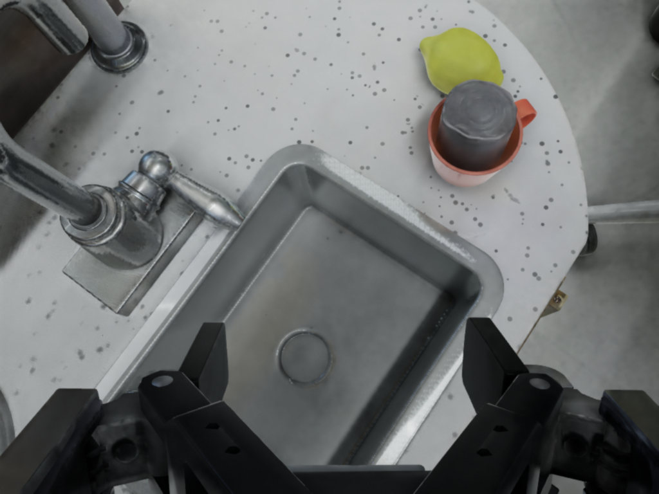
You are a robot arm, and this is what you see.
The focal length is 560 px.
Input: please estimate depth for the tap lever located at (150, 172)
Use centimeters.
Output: 34.4
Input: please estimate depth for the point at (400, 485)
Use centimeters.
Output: 10.8
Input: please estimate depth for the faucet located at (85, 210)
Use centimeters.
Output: 29.9
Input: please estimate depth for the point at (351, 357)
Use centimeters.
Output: 42.5
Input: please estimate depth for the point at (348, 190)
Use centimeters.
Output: 38.3
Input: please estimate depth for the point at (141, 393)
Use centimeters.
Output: 12.8
